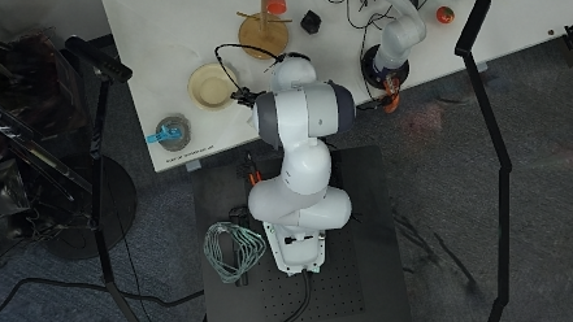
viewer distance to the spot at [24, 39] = 2.37 m
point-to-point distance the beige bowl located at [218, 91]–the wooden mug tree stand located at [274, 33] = 0.27 m
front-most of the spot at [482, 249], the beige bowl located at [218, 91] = the beige bowl located at [218, 91]
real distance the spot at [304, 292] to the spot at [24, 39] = 1.41 m
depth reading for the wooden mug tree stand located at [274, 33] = 2.08 m
